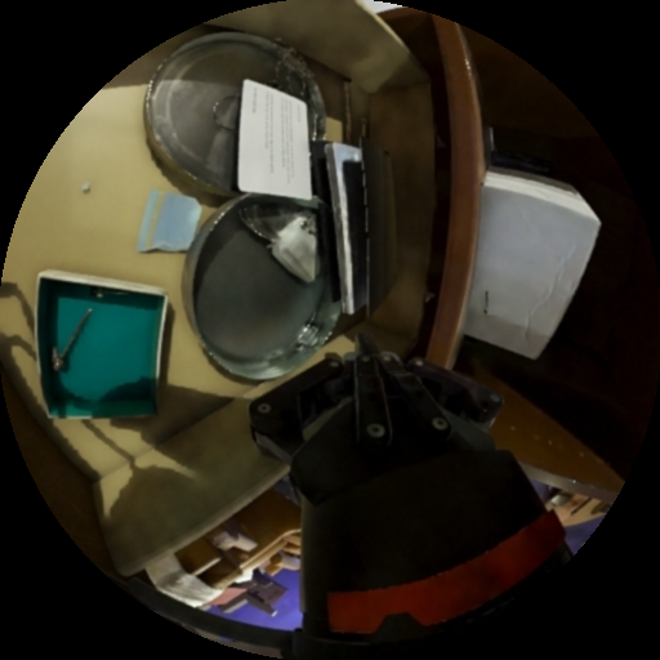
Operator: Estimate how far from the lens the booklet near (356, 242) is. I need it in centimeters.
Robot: 15.6
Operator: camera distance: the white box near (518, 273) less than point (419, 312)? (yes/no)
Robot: Yes
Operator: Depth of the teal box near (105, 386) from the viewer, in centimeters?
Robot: 8.2
